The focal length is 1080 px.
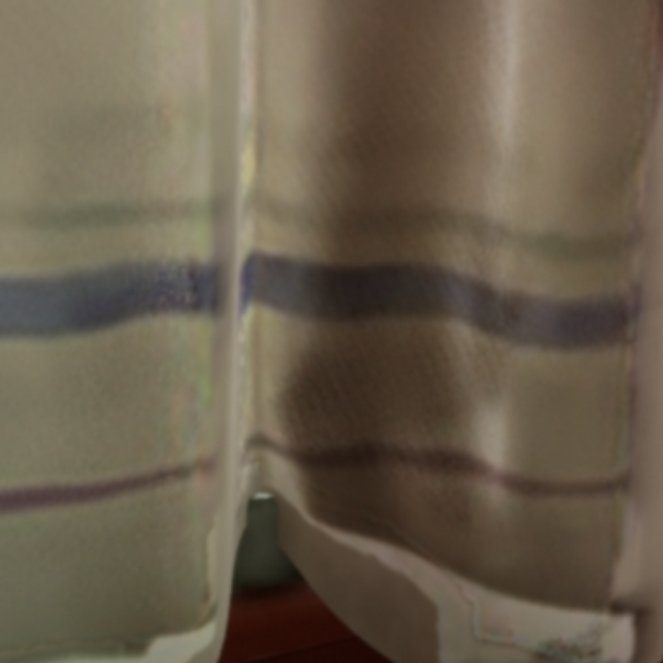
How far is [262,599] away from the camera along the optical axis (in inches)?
14.09

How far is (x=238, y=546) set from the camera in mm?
354

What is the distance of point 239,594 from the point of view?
36.1 centimetres

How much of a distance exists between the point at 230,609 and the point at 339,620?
1.48 inches

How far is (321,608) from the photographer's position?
1.177 ft

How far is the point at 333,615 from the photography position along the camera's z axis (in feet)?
1.183

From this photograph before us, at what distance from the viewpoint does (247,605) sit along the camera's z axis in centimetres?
35.4

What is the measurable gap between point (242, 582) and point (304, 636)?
2.7cm

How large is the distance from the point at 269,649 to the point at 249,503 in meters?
0.048

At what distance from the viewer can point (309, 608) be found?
1.172ft

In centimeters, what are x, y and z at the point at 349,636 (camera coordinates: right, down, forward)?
(0.6, 10.2, 36.7)

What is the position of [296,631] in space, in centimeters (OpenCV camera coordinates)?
(-1.1, 9.8, 35.6)

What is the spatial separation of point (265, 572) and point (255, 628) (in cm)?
1.9

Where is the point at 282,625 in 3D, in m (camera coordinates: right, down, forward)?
(-0.016, 0.095, 0.353)

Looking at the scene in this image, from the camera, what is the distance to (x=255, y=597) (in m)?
0.359

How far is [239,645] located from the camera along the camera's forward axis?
34.9 centimetres
